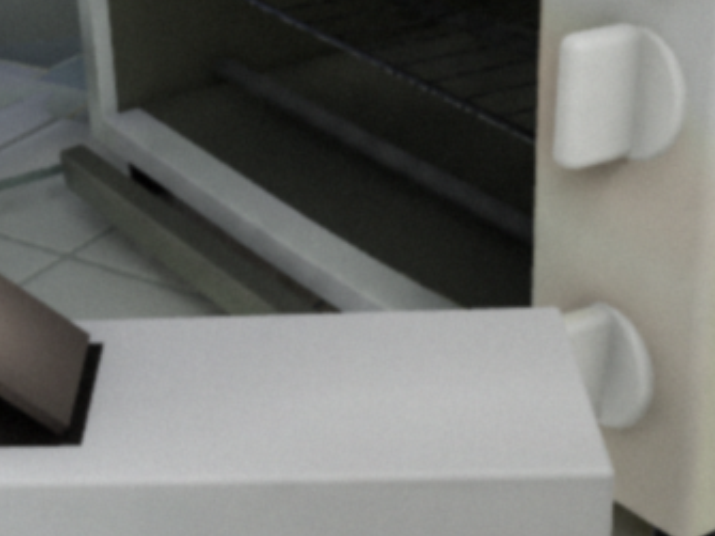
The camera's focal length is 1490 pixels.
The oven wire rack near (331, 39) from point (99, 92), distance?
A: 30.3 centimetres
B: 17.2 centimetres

B

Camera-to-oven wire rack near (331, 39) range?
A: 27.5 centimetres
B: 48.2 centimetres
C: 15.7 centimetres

B

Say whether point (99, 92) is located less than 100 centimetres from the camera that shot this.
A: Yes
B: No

A

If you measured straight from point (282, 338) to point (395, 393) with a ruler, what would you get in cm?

2.1 centimetres.

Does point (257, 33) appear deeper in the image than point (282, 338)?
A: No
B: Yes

B

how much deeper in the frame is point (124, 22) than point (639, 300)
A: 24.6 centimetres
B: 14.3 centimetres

A

